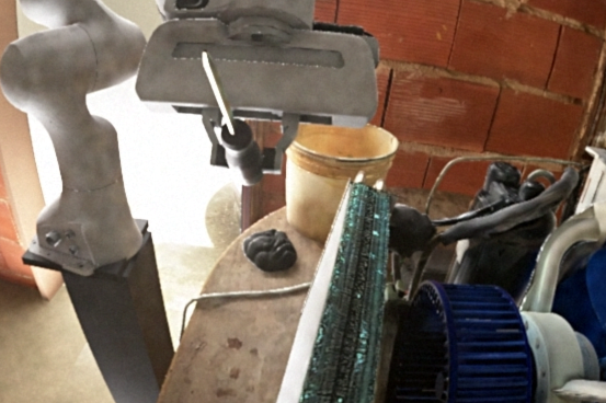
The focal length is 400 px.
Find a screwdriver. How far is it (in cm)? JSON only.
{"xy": [248, 150], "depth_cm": 27.0}
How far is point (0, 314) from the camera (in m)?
1.32
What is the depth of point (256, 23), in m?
0.31
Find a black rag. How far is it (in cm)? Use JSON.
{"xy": [270, 254], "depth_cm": 66.4}
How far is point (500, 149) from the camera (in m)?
1.06
